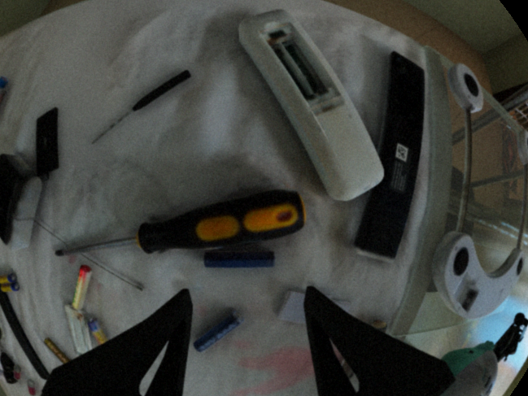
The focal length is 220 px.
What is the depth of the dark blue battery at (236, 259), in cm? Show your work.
True size ≈ 4.3 cm
Edges: (204, 259), (276, 259)
Size in the image = 276 - 204 = 72 px
Distance = focal length · true size / size in the image = 220 · 4.3 / 72 = 13.1 cm
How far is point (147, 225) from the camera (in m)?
0.127
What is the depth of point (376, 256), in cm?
13.1
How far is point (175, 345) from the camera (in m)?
0.083
